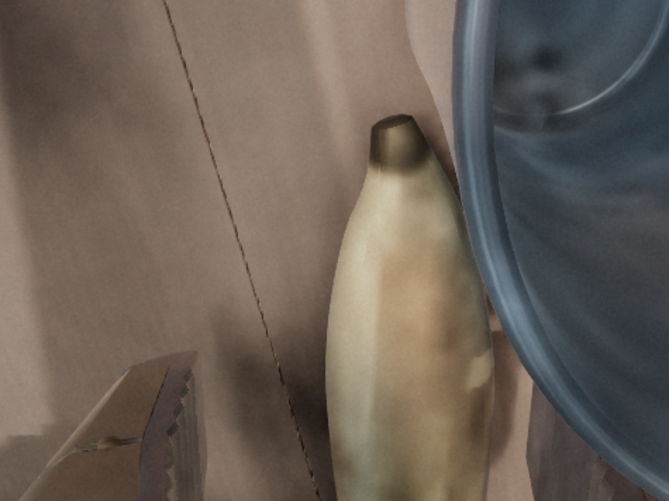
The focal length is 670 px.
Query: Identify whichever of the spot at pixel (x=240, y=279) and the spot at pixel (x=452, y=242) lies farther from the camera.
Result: The spot at pixel (x=240, y=279).
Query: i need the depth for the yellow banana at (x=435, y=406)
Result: Its depth is about 4.9 inches.
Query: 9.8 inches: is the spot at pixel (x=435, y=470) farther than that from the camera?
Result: No
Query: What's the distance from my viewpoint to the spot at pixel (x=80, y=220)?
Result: 5.6 inches, roughly.
